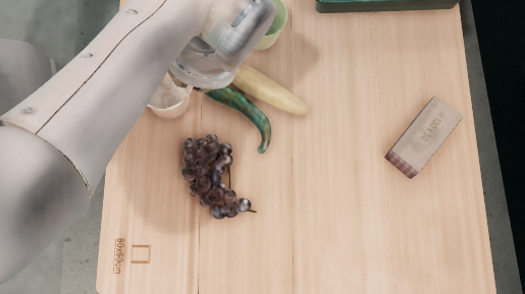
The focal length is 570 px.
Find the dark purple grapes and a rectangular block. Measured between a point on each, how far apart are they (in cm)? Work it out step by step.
Dark purple grapes: at (194, 163), depth ≈ 88.8 cm
Rectangular block: at (441, 124), depth ≈ 88.4 cm
Difference in the image plane ≈ 39.0 cm
Depth difference = 88.8 - 88.4 = 0.4 cm
Distance = sqrt(difference in the image plane^2 + depth difference^2) = sqrt(39.0^2 + 0.4^2) = 39.0 cm
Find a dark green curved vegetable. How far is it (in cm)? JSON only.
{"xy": [241, 105], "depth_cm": 92.3}
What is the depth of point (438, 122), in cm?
88.6
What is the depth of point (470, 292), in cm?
84.2
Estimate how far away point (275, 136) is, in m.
0.929
